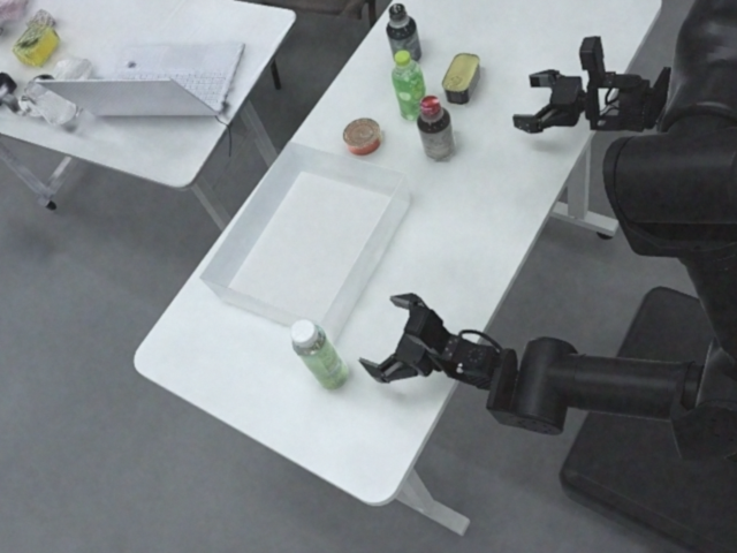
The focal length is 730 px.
1. Find the depth of the white capped bottle at pixel column 324, row 370. [cm] Say it as you would aloud.
One hundred eighteen centimetres.
2. I'm trying to tell which is farther from the camera, the yellow box at pixel column 30, row 51 or the spot at column 656, row 37.
The spot at column 656, row 37.
3. How far is the white bin at pixel column 290, row 257 away from the yellow box at pixel column 30, row 51, in cm? Say it as you would aloud.
One hundred sixteen centimetres.
4. How long would a straight line from the white capped bottle at pixel column 324, row 370 to the laptop at pixel column 194, row 69 be, in cm? Say it as you would aloud.
One hundred seven centimetres.
